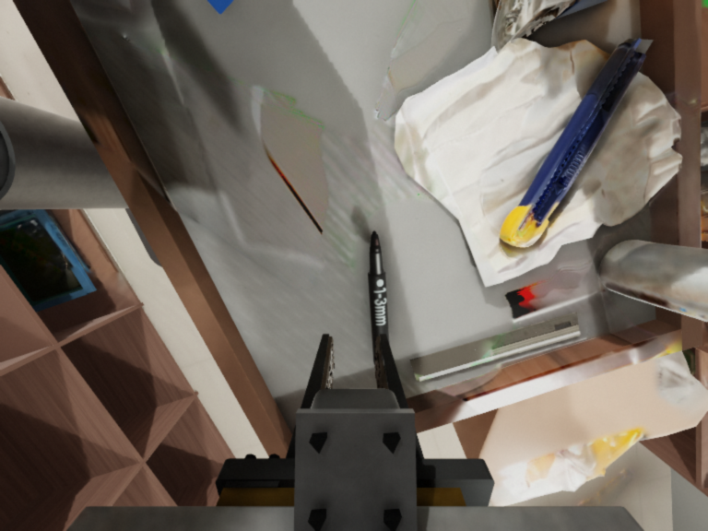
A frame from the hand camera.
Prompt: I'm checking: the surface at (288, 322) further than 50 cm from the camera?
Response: No

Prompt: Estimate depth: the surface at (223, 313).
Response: 21.7 cm

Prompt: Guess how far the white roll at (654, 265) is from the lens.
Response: 19.0 cm

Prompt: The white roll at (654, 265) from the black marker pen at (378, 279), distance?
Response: 20.9 cm

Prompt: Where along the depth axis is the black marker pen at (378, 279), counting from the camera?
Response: 20.7 cm

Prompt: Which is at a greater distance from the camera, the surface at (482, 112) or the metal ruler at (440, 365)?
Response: The metal ruler at (440, 365)

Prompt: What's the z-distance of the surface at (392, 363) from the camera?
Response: 13.2 cm

